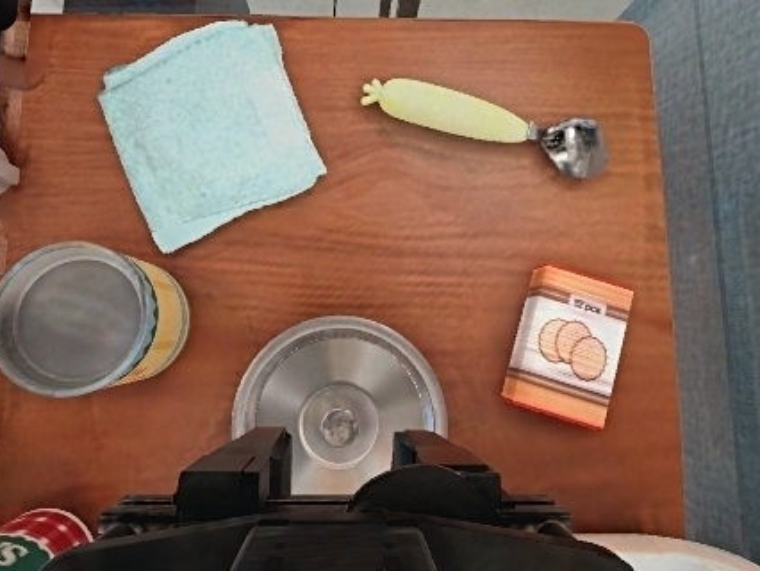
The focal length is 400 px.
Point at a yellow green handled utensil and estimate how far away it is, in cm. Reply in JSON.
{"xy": [452, 109], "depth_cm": 21.8}
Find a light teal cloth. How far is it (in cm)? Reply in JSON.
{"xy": [191, 173], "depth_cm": 22.8}
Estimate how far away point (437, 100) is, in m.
0.217
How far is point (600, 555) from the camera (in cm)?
6.7
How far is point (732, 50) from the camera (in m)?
0.269
